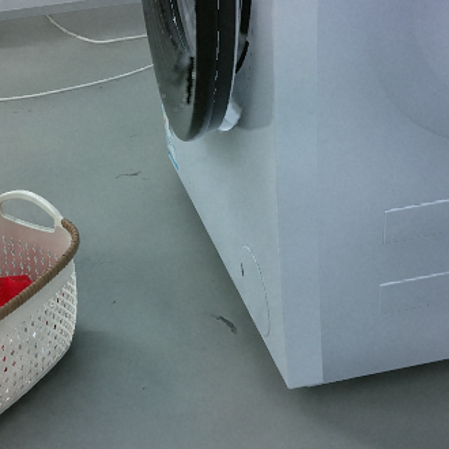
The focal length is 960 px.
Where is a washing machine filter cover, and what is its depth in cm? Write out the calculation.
Pixel: (251, 276)
Edge pixels: (243, 245), (266, 337)
Apparent size = sqrt((266 - 243)**2 + (337 - 245)**2) = 95 px
True size ~ 11.0 cm
Distance = focal length * true size / apparent size = 960 * 11.0 / 95 = 111.2 cm
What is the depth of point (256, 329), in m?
1.203
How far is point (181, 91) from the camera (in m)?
1.110
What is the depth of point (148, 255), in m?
1.368
